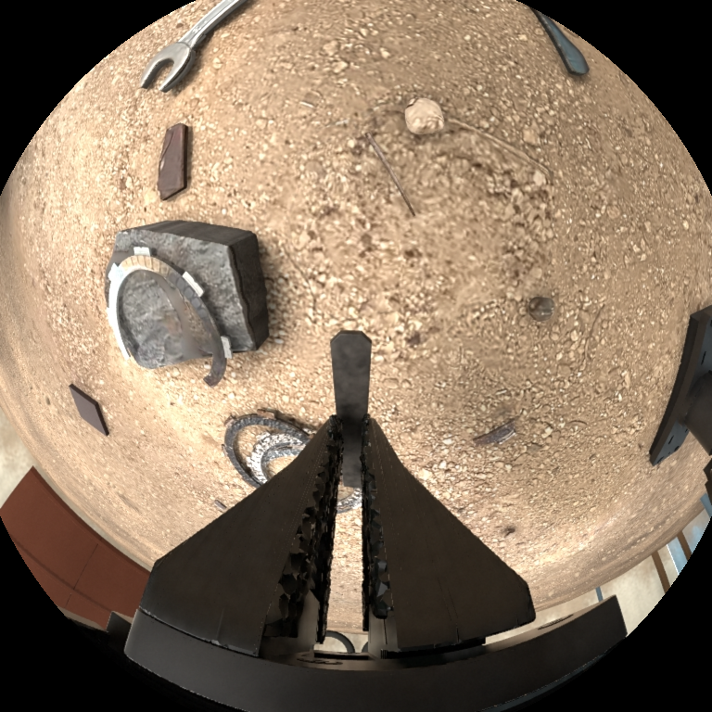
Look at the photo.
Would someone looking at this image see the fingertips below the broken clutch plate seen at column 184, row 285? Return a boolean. true
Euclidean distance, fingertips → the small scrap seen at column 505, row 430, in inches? 6.0
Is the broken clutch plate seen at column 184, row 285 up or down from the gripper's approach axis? up
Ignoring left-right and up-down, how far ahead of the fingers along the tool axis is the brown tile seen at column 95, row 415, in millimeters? 93
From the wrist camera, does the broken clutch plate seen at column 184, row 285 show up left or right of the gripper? left
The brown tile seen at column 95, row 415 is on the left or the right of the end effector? left
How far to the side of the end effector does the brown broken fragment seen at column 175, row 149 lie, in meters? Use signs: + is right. -0.117
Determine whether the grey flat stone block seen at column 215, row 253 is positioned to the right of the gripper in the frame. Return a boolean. false
